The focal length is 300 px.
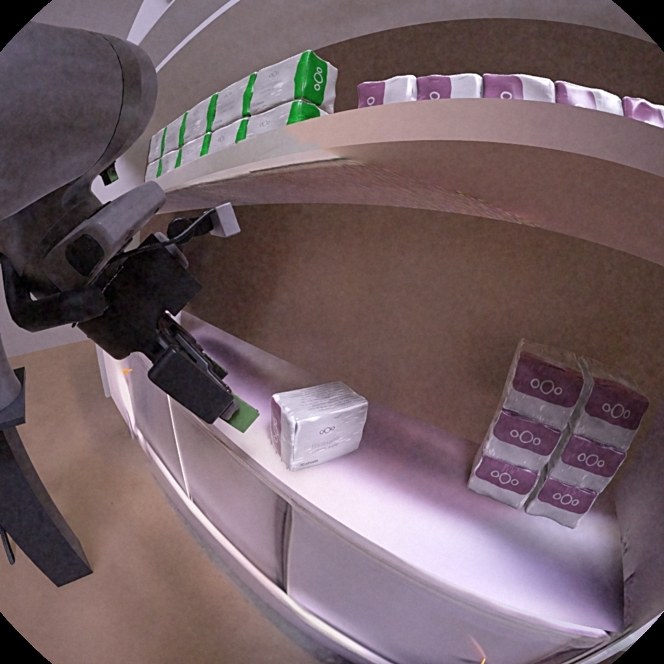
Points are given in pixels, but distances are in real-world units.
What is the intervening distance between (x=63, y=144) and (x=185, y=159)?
43.9 cm

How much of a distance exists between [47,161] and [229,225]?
0.430ft

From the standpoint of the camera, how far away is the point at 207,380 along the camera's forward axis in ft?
0.606

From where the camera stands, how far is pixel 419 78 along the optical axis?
0.184 meters

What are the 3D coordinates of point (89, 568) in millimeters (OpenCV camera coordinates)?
(-579, 564, 379)

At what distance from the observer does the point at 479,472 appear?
11.23 inches

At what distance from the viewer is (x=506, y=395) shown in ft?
0.871

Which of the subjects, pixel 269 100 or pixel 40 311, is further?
pixel 269 100

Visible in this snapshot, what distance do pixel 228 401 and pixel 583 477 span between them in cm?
35.0

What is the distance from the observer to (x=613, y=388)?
188mm

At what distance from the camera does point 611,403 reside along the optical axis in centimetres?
18.8

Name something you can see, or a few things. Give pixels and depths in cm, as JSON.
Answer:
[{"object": "white pack", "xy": [318, 85], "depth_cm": 26.7}]

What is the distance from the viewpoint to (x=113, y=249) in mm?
126

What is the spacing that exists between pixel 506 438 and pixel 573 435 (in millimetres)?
73

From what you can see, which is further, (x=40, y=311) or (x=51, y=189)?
(x=40, y=311)

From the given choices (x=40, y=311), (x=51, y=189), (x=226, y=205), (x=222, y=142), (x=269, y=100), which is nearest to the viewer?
(x=51, y=189)

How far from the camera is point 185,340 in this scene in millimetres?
217

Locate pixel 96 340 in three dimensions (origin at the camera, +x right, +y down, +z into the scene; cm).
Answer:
(-17.2, 0.6, 17.2)
